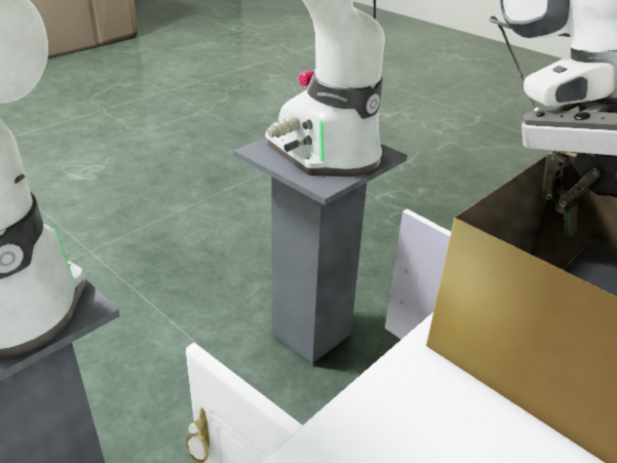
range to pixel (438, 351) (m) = 0.7
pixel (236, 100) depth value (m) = 2.5
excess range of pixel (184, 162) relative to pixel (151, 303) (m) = 0.6
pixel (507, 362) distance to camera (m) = 0.6
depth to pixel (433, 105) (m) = 2.5
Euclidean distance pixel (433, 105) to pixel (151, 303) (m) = 1.6
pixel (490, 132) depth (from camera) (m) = 2.3
